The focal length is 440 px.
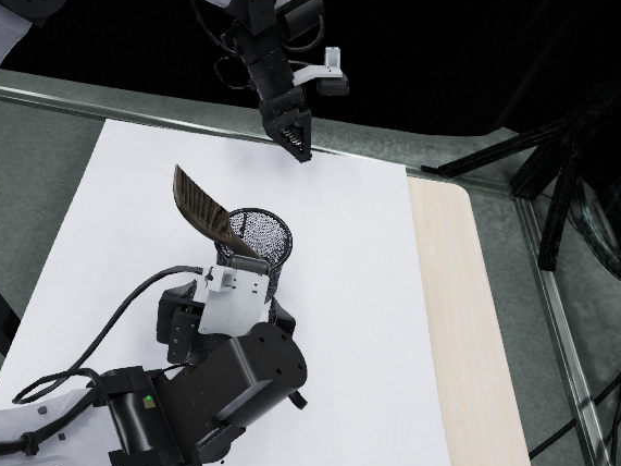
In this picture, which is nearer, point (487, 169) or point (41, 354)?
point (41, 354)

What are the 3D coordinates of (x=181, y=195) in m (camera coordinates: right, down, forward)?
(-0.125, -0.036, 0.412)

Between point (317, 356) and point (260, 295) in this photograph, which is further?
point (317, 356)

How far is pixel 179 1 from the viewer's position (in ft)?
4.203

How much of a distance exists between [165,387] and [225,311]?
3.67 inches

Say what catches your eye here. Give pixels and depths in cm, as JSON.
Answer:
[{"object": "dark brown comb", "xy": [205, 210], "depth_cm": 45.2}, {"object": "black wire mesh cup", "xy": [277, 267], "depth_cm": 48.8}]

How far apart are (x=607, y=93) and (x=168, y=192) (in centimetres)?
131.0

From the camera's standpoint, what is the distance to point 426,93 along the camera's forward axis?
1537mm

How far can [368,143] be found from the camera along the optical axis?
1776 millimetres

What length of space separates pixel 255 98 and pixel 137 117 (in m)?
0.440

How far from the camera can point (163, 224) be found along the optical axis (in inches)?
23.65

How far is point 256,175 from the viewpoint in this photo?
69.0 cm

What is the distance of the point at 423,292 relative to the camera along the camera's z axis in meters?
0.658

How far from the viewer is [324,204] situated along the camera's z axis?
68.7 cm

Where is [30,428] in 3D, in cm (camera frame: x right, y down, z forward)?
(-14.7, 10.2, 21.6)

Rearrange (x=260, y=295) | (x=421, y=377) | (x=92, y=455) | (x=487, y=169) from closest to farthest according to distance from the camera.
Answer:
(x=92, y=455) → (x=260, y=295) → (x=421, y=377) → (x=487, y=169)

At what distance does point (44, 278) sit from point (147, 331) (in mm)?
148

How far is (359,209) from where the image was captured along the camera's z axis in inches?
27.42
